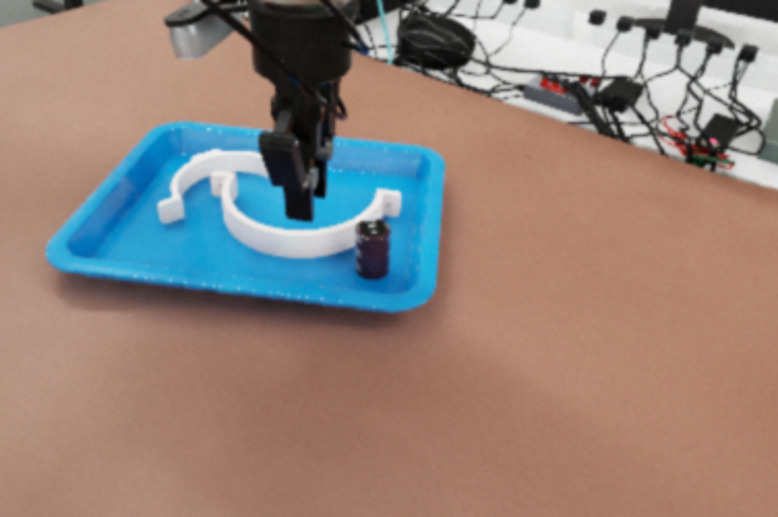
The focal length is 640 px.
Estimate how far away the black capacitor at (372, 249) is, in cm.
56.5
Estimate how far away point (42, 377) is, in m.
0.47
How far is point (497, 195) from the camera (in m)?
0.71
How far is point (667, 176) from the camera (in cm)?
76.7
